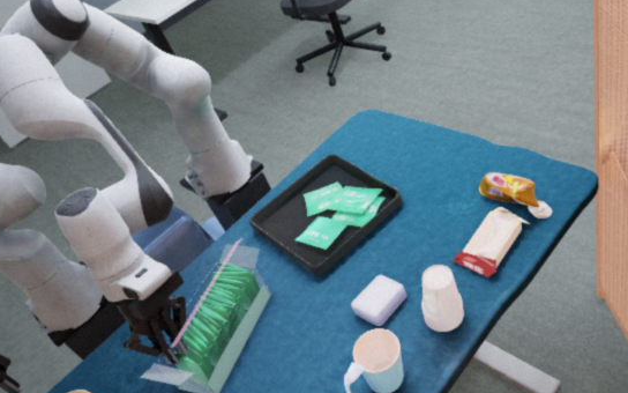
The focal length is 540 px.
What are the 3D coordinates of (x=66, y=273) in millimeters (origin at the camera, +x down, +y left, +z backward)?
(174, 562, -1255)

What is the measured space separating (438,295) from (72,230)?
23.38 inches

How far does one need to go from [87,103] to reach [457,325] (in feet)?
2.52

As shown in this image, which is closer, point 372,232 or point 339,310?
point 339,310

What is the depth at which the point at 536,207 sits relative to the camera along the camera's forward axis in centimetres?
108.3

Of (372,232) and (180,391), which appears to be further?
(372,232)

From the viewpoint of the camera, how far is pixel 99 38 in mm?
1135

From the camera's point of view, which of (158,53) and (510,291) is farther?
(158,53)

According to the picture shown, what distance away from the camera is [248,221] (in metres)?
1.38

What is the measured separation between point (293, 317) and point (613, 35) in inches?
33.36

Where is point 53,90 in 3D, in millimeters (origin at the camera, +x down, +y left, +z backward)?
(-184, 451, -949)

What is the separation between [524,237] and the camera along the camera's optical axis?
1.05m

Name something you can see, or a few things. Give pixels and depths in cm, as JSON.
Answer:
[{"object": "black tray", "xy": [290, 205], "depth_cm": 136.6}, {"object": "light blue pitcher", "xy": [367, 355], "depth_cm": 93.1}, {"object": "clear box", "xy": [221, 354], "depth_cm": 103.2}]

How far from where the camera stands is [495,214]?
3.560 feet

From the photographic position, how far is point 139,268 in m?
0.90

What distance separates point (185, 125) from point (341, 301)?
0.59 m

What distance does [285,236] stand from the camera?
50.66 inches

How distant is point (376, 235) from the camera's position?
1.19 meters
